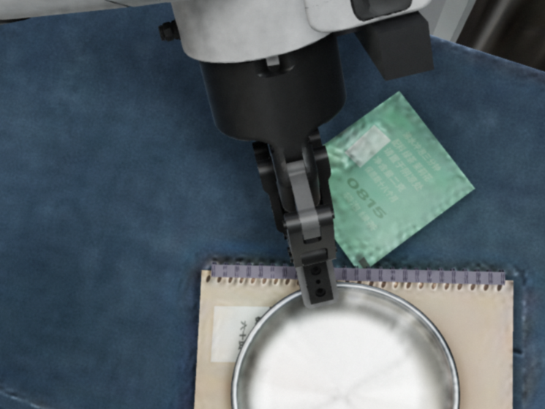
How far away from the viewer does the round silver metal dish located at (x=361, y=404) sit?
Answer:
~58.8 cm
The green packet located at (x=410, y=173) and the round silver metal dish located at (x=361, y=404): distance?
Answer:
~15.5 cm
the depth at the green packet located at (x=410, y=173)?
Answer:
~62.7 cm
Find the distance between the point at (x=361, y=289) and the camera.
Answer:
~58.2 cm
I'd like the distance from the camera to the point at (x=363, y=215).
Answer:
~62.3 cm
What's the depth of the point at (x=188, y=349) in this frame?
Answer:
~61.7 cm
